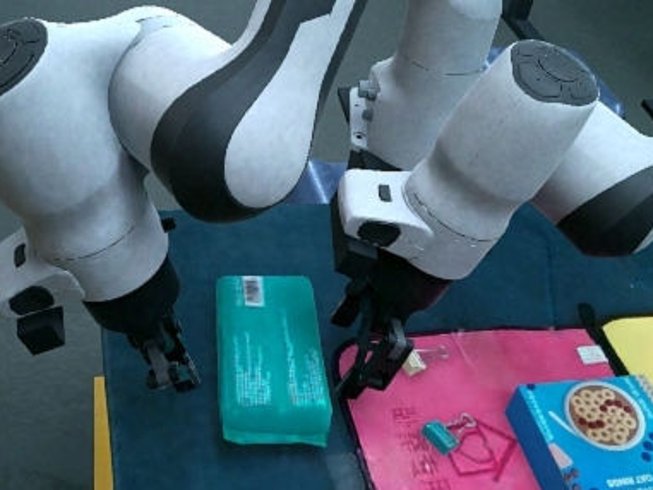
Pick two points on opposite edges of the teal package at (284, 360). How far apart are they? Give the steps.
Physical size ≈ 9.6 cm
Edge pixels: (217, 362), (323, 360)
Size in pixels = √((323 - 217)² + (362 - 360)²) = 106 px
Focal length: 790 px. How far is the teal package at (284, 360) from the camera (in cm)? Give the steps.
Distance from the camera = focal length · physical size / size in pixels = 790 · 9.6 / 106 = 71.5 cm
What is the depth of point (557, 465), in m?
0.672
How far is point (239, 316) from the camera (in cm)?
74.3
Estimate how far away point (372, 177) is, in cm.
63.8
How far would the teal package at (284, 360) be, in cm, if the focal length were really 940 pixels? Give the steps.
Distance from the camera = focal length · physical size / size in pixels = 940 · 9.6 / 106 = 85.1 cm
